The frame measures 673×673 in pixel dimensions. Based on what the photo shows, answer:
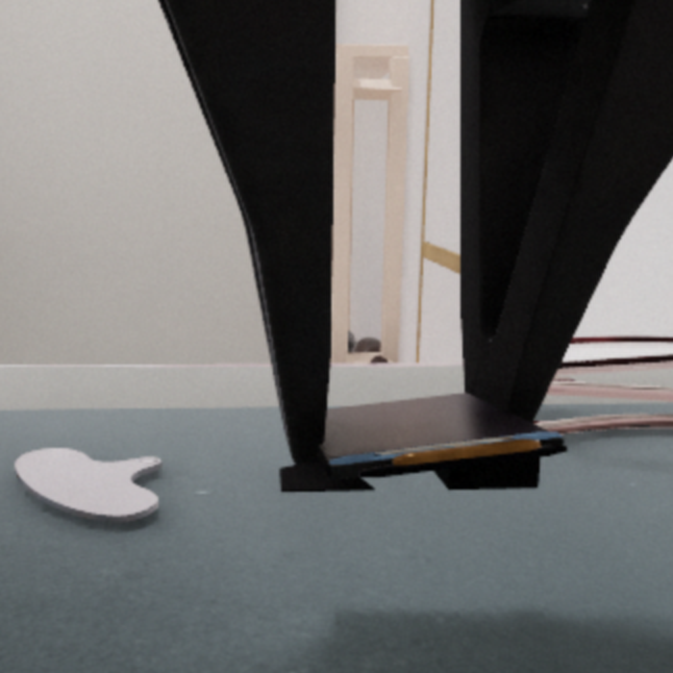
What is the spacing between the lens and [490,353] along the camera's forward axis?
0.111m

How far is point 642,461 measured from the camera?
0.179 meters

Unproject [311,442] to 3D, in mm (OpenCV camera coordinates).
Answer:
(-3, 13, 99)

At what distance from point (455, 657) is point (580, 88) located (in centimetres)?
7.0

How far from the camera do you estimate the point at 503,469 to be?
9.5 centimetres

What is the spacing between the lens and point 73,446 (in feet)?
0.592

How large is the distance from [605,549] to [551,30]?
0.083 metres

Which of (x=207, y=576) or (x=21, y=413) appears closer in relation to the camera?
(x=207, y=576)

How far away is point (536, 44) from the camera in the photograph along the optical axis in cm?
12.3

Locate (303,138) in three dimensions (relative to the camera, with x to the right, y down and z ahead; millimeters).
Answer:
(-3, -19, 78)

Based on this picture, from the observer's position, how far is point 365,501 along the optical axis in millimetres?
153

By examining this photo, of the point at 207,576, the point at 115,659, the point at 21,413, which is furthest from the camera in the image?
the point at 21,413

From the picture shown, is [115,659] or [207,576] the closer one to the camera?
[115,659]

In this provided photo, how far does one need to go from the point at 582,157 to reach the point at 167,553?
8.8 centimetres

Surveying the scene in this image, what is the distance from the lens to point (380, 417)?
4.35 inches

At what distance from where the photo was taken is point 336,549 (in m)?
0.133

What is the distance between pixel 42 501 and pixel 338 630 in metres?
0.068
